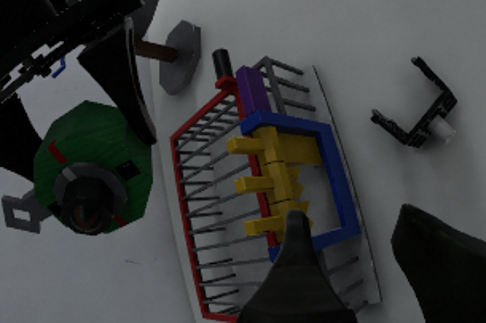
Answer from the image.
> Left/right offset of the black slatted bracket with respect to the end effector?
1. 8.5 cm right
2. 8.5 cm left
1
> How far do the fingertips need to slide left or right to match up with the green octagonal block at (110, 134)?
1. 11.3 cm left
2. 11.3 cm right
1
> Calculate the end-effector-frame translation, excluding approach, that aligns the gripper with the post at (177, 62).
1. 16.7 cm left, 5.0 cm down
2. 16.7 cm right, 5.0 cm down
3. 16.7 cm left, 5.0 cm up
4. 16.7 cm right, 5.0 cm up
3
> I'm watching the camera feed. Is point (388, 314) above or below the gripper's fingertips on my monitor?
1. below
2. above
1
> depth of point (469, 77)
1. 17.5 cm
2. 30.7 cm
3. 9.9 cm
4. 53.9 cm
1
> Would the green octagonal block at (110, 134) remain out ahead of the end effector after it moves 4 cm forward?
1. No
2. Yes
1
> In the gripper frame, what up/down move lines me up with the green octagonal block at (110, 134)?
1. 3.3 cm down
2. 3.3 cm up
2
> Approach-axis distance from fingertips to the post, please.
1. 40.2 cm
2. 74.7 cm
1
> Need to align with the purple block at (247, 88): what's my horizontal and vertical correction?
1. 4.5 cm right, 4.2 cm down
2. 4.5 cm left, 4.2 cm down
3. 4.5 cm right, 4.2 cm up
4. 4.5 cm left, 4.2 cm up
4
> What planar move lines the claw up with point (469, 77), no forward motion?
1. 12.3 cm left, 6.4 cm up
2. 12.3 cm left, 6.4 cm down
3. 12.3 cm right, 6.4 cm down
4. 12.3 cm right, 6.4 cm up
4
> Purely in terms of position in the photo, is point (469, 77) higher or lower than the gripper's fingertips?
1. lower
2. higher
2
